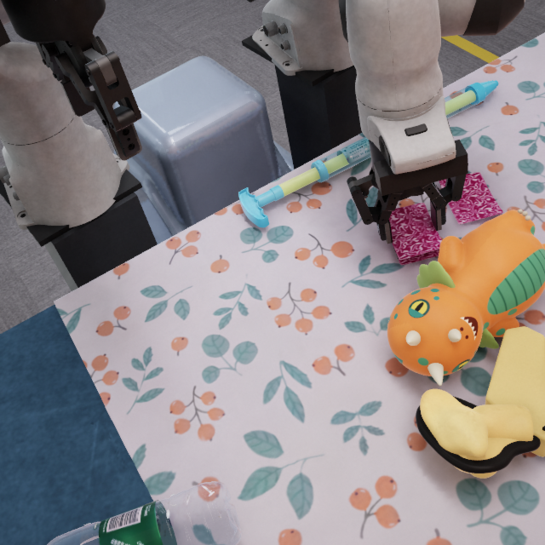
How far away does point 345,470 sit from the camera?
2.277ft

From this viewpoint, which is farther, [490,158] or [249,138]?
[249,138]

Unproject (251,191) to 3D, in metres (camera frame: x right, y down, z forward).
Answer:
(-0.037, -0.144, 1.243)

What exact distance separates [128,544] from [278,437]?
18.9 centimetres

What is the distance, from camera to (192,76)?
120.5 centimetres

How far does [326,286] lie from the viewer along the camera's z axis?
856mm

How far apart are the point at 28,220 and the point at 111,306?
0.747ft

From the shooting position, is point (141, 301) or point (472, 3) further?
point (141, 301)

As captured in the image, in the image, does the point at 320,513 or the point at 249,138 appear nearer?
the point at 320,513

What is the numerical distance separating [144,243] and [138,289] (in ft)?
0.672

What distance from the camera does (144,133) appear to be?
113.4 cm

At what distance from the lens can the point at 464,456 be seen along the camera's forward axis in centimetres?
62.3

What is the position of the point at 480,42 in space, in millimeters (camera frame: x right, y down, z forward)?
(734, -812, 2467)

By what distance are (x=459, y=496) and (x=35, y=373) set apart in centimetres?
50.5

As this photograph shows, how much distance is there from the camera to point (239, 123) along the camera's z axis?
1.141 meters

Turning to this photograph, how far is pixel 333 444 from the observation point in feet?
2.346

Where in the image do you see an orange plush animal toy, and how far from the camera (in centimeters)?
(490, 272), 70.7 centimeters

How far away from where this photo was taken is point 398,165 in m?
0.681
